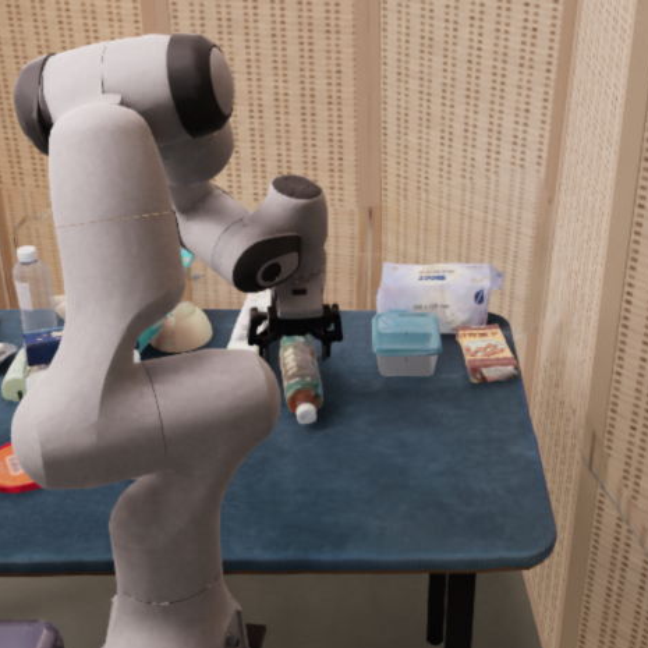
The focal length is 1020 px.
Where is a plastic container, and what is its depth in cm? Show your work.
Location: (402, 369)
Edge pixels: (379, 365), (434, 366)
Apparent span = √((434 - 379)² + (366 - 365)²) = 55 px
Real span ≈ 9.3 cm
Distance from the camera = focal length · real span / apparent span = 1020 · 9.3 / 55 = 172.5 cm
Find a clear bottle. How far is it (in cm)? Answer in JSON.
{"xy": [35, 272], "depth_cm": 173.2}
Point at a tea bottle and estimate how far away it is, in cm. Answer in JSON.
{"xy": [304, 375], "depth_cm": 161.7}
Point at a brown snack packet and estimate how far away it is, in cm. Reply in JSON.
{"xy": [487, 351], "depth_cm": 175.6}
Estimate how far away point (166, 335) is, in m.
1.776
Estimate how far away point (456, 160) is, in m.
2.213
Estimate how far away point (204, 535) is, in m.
1.032
